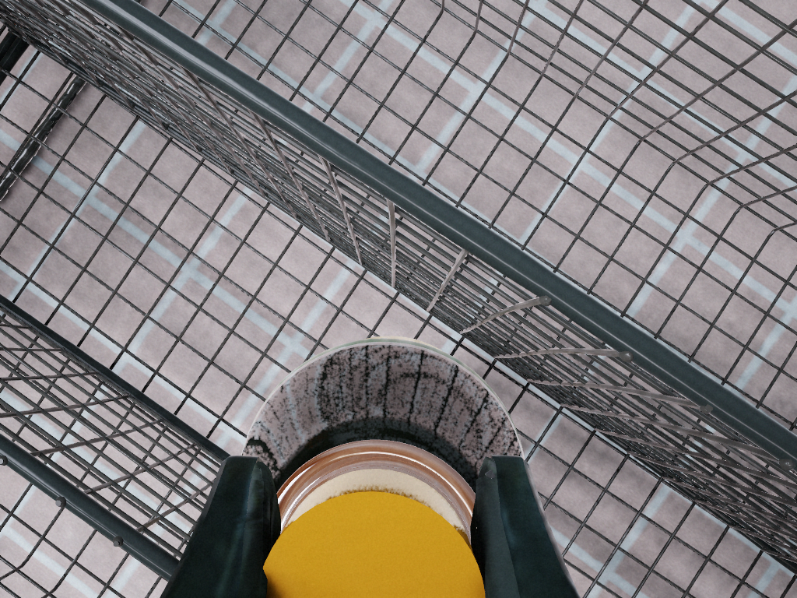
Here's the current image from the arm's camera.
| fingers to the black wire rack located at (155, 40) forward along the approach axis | 4.1 cm |
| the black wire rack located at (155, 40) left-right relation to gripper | Left |
